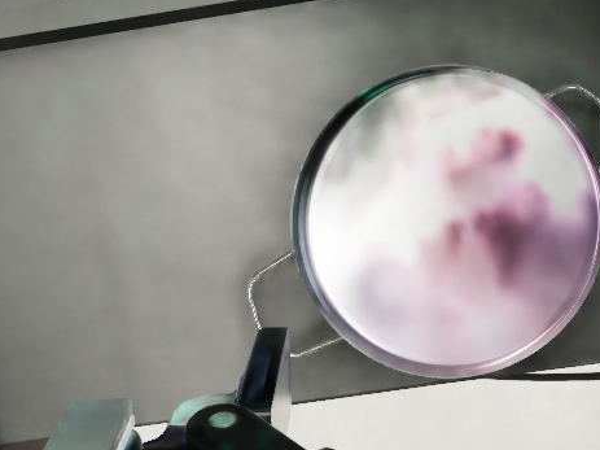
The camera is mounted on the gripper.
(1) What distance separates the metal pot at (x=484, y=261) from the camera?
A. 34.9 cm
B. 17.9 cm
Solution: B.
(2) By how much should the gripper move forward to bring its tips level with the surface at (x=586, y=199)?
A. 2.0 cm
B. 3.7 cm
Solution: A.
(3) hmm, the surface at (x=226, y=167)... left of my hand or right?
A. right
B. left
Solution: B.
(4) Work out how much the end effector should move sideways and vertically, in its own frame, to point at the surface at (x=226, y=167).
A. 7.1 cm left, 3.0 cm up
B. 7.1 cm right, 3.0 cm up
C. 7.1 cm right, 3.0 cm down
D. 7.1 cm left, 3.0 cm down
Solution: A.
